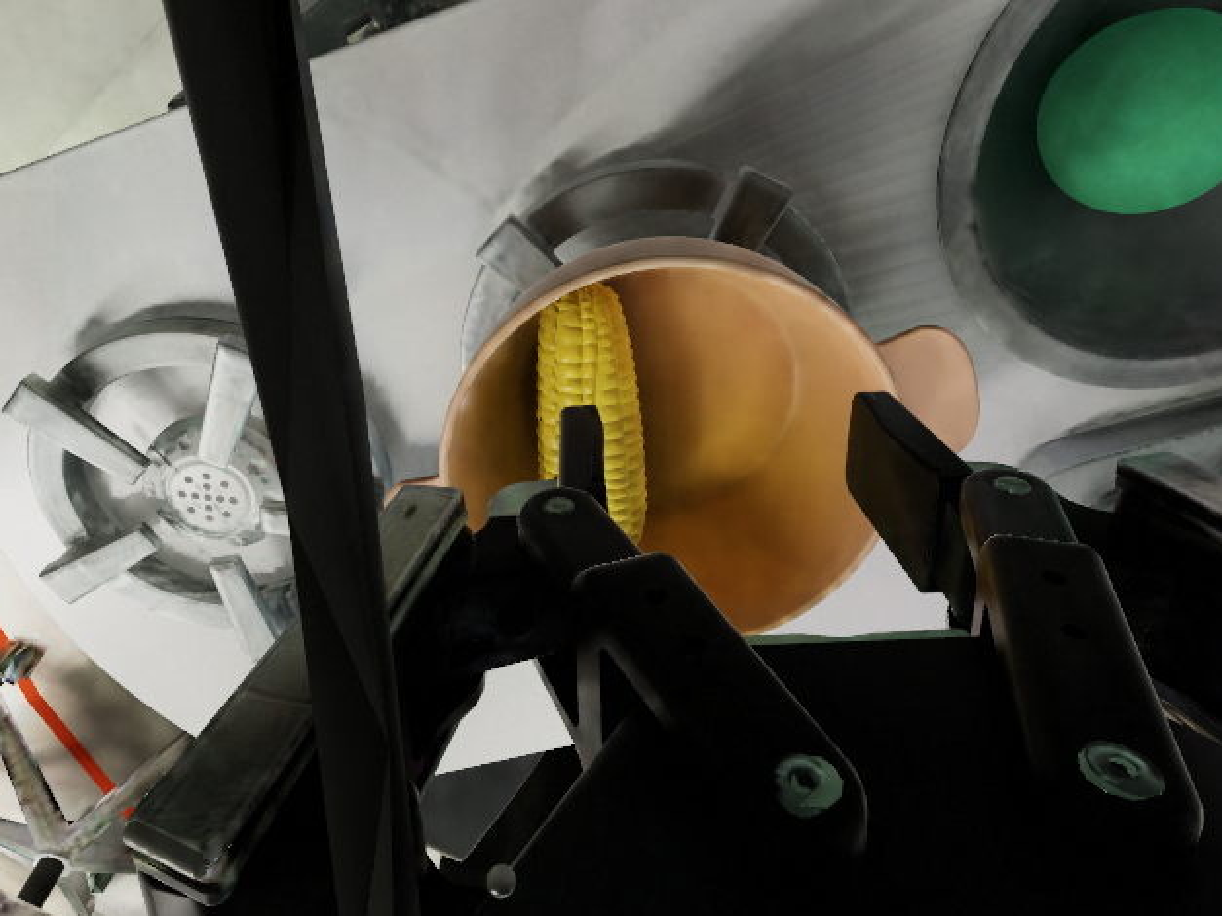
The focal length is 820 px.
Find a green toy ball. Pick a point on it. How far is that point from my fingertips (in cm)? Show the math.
Where the fingertips would meet: at (721, 433), depth ≈ 16.8 cm
Green toy ball: at (1164, 92), depth ≈ 24.6 cm
Forward = object depth - fingertip depth = 24.6 - 16.8 = 7.8 cm
Right of the fingertips ≈ 14.8 cm
Down from the fingertips ≈ -9.5 cm
Distance = sqrt(forward^2 + right^2 + down^2) = sqrt(7.8^2 + 14.8^2 + (-9.5)^2) = 19.2 cm
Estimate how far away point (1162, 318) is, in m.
0.29
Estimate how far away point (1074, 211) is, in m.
0.31
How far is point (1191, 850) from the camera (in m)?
0.06
